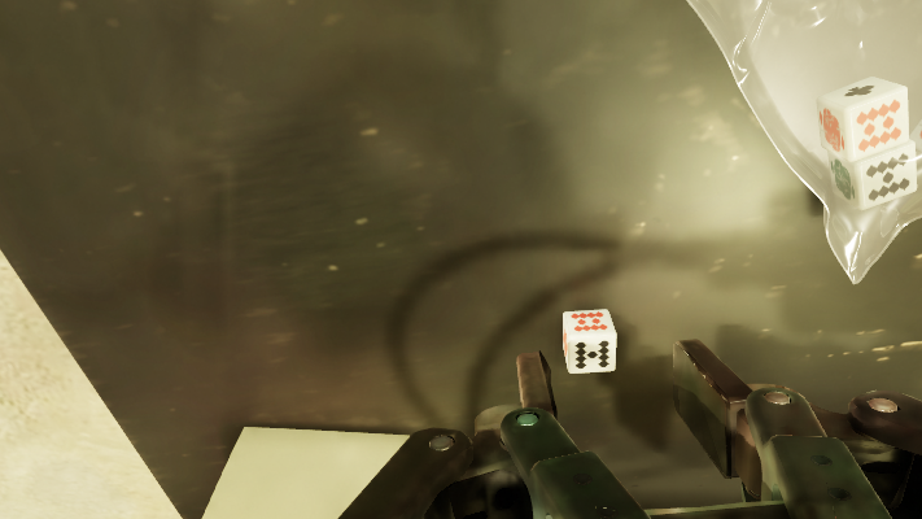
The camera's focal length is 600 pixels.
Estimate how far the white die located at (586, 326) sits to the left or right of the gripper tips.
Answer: Left by 0.2 centimeters.
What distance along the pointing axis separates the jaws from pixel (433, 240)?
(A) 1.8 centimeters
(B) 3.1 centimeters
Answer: B
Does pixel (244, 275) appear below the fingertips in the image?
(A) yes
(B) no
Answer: B
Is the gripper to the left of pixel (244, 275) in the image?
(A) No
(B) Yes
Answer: A
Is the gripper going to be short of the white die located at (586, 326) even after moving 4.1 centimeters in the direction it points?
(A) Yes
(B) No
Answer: B
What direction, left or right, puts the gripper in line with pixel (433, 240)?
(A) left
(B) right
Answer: A
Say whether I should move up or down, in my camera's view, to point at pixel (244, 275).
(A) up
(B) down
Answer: A
